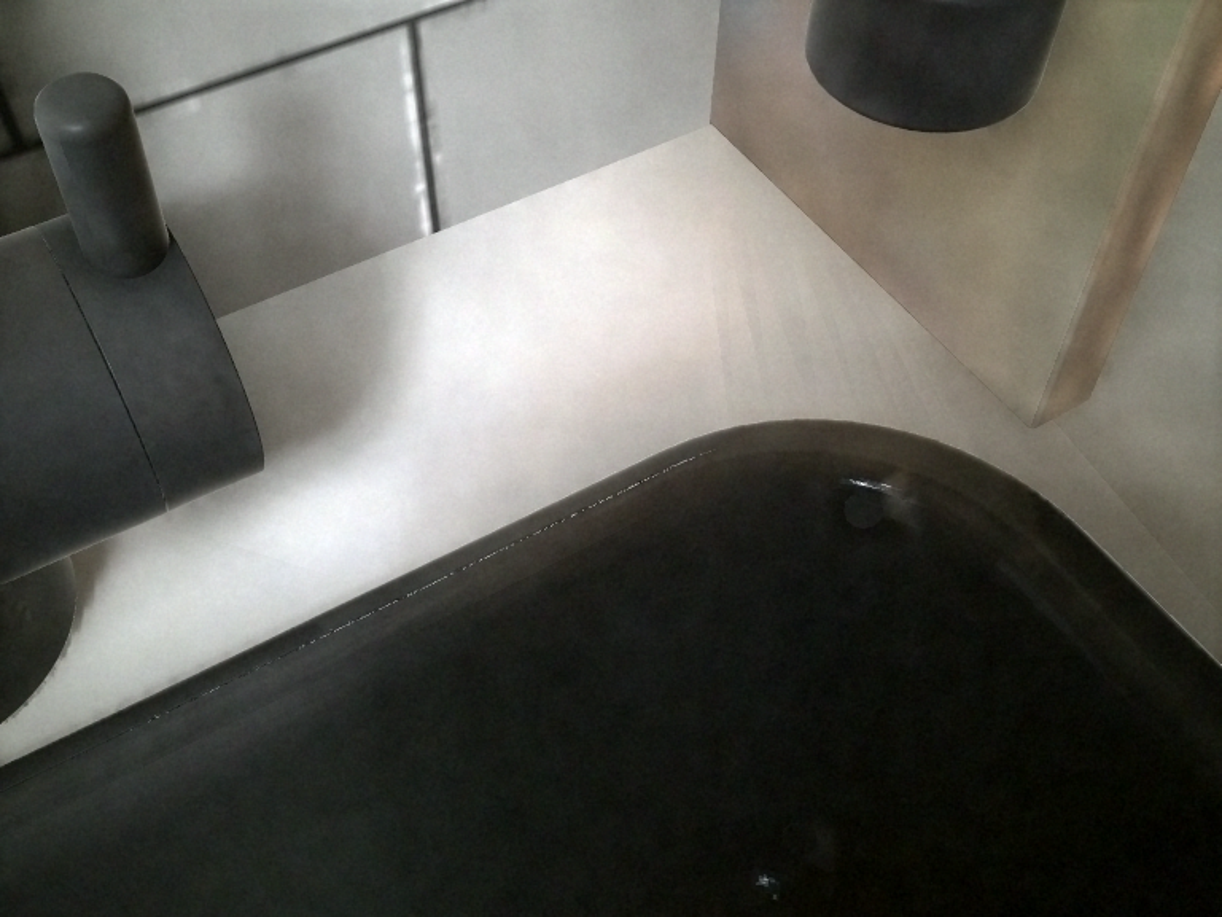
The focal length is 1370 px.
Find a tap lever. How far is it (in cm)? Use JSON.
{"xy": [143, 314], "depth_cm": 13.0}
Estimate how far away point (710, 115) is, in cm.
20.9
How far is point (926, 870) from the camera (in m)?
0.178
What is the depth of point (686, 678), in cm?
17.6
